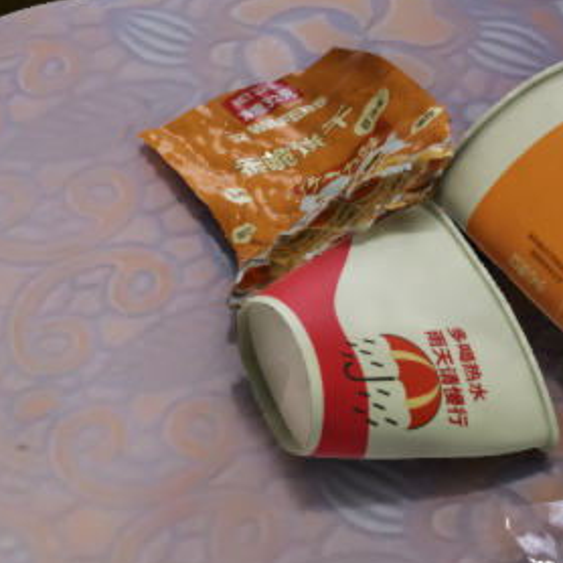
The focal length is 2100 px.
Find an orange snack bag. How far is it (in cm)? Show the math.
Location: (290, 136)
Endpoints: (209, 208), (427, 93)
Size in the image = sqrt((427 - 209)**2 + (208 - 93)**2) = 246 px
Physical size ~ 8.3 cm
Depth = focal length * physical size / size in the image = 2100 * 8.3 / 246 = 70.9 cm
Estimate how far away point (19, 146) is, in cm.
74.3
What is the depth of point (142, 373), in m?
0.688
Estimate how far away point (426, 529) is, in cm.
65.1
